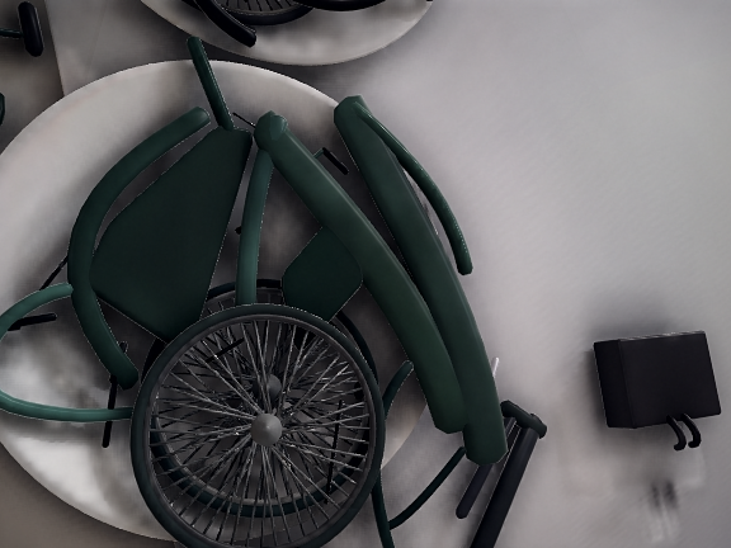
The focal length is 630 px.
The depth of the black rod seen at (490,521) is 20.0 cm.
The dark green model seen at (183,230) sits 17.2 cm from the camera.
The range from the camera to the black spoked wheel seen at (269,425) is 16.4 cm.
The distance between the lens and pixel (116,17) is 19.4 cm.
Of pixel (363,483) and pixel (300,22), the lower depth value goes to pixel (363,483).
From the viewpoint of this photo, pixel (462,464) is 20.6 cm away.
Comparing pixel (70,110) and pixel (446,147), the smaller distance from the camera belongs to pixel (70,110).
